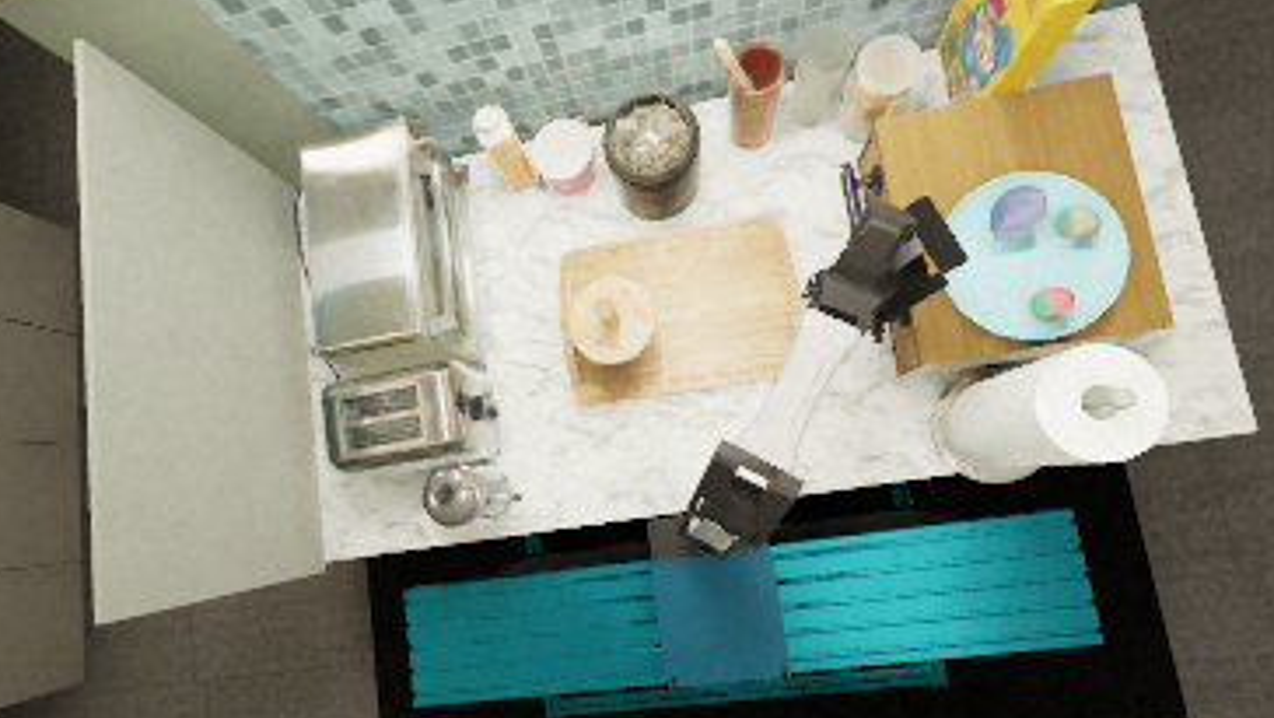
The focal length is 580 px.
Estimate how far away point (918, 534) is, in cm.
102.6
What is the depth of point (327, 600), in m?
1.867
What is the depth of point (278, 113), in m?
1.007
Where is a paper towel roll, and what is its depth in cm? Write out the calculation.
Position in the image: (1044, 422)
Edges: (1054, 354), (1062, 465)
Size in pixels = √((1062 - 1054)² + (465 - 354)²) = 111 px
Physical size ≈ 13.6 cm
Depth = focal length × physical size / size in pixels = 580 × 13.6 / 111 = 71.1 cm
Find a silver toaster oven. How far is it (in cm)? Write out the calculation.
Position in the image: (418, 309)
Edges: (308, 252), (472, 237)
Size in pixels = √((472 - 308)² + (252 - 237)²) = 165 px
Physical size ≈ 27.9 cm
Depth = focal length × physical size / size in pixels = 580 × 27.9 / 165 = 98.1 cm
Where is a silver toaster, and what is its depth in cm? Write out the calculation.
Position in the image: (442, 404)
Edges: (325, 433), (496, 404)
Size in pixels = √((496 - 325)² + (433 - 404)²) = 173 px
Physical size ≈ 28.4 cm
Depth = focal length × physical size / size in pixels = 580 × 28.4 / 173 = 95.2 cm
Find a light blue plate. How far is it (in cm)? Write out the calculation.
Position in the image: (1037, 257)
Edges: (1037, 172), (1037, 339)
Size in pixels = 339 - 172 = 167 px
Physical size ≈ 25.1 cm
Depth = focal length × physical size / size in pixels = 580 × 25.1 / 167 = 87.2 cm
